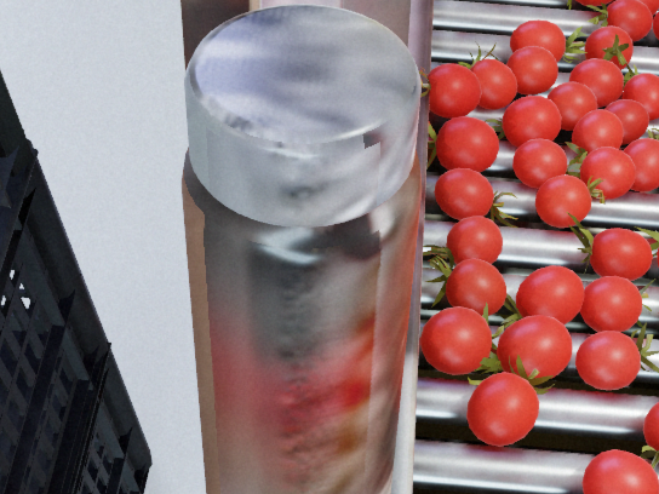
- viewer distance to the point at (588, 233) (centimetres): 55.8
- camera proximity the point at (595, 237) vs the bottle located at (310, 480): bottle located at (310, 480)
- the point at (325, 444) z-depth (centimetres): 37.2
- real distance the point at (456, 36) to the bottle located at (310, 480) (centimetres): 37.4
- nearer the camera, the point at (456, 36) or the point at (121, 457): point at (456, 36)
